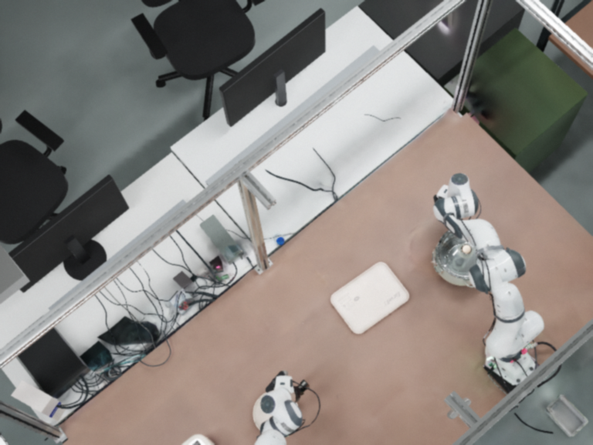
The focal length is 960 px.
> The light green pot near (x=444, y=275) is how far from the camera? Tell me briefly.
The light green pot near (x=444, y=275) has a depth from the camera of 13.9 feet.
> How far do you reckon the light green pot near (x=444, y=275) is from point (x=337, y=304)? Tell me briefly.
Point (x=337, y=304) lies at a distance from the light green pot near (x=444, y=275) of about 1.6 feet.
> Find the distance between the light grey rectangular container near (x=570, y=425) and the camera. Tell me briefly.
Looking through the camera, the light grey rectangular container near (x=570, y=425) is about 15.7 feet away.
> Depth of the white tray near (x=354, y=300) from the viewer? Tell me briefly.
The white tray near (x=354, y=300) is at a depth of 14.1 feet.
